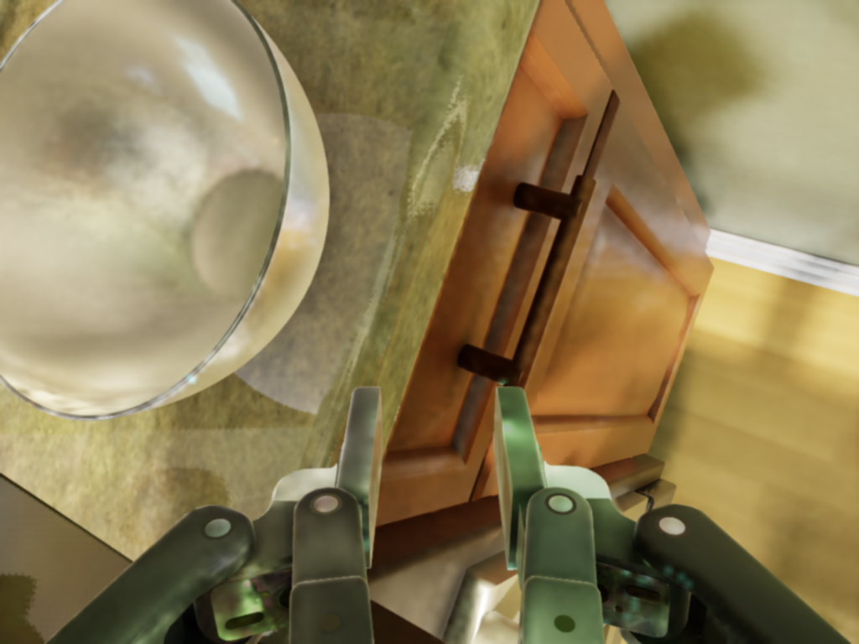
Estimate how far from the lens the spot at pixel (14,241) is.
Around 0.240 meters
What lateral offset separates the spot at pixel (271,29) from the gripper's fingertips?
Left 0.056 meters
does the spot at pixel (340,375) fall within 0.092 meters of gripper tips
Yes
Which way to the spot at pixel (14,241) from the tool tip, left or right?
Left
